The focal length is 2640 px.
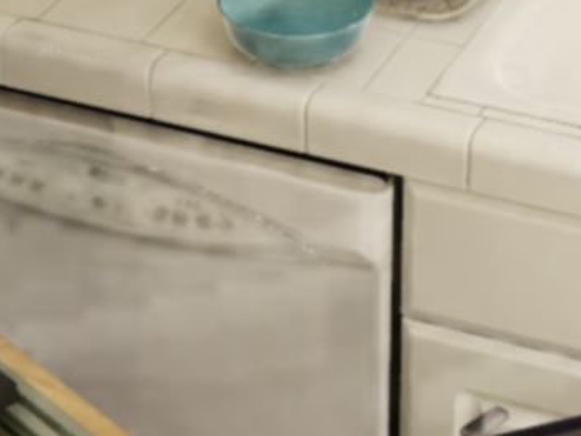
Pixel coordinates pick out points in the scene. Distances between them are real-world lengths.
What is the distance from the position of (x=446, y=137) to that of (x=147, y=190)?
32.2 centimetres

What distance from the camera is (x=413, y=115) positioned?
7.692ft

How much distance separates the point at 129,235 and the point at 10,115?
6.35 inches

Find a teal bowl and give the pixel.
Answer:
[320,5]

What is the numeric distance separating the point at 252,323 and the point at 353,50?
28.3cm

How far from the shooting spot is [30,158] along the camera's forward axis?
8.309 ft

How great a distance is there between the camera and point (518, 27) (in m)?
2.494

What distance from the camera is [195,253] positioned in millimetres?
2510

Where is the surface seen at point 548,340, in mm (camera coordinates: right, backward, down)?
(234, -2403, 111)

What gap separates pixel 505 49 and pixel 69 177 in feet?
1.422

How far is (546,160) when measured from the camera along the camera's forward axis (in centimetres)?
229.4

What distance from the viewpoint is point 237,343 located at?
254.4cm

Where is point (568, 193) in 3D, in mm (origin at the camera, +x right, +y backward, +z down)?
(242, -2300, -21)

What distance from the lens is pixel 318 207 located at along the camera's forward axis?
2.415 meters

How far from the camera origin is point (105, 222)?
2.532 meters
